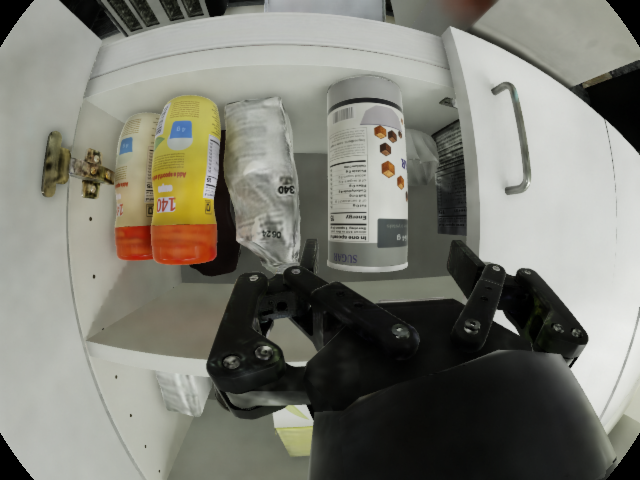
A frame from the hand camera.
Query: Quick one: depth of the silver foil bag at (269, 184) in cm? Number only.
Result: 24.7
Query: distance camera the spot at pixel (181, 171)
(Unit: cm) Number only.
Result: 21.1
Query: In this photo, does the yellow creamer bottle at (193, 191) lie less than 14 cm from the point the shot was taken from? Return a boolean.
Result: false
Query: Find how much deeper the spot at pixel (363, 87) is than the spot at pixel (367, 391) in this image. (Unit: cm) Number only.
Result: 13.9
